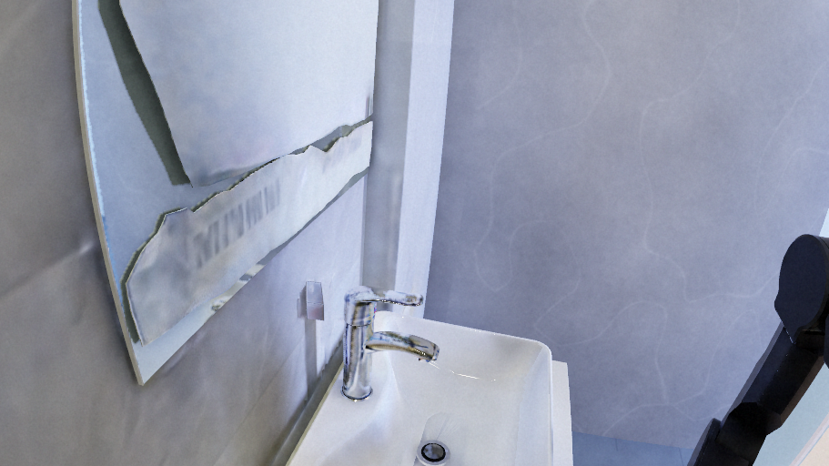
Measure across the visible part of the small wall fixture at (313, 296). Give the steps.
Physical size ~ 5.3 cm
Endpoints: (313, 281), (315, 319)
Size in pixels = sqrt((315 - 313)**2 + (319 - 281)**2) = 38 px
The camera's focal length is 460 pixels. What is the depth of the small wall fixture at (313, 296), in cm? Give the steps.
Distance = focal length * physical size / size in pixels = 460 * 5.3 / 38 = 64.2 cm
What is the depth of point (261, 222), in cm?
44.7
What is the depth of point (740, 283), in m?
1.122
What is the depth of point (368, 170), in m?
0.790
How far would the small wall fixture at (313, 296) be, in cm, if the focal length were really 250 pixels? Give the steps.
Distance = focal length * physical size / size in pixels = 250 * 5.3 / 38 = 34.9 cm
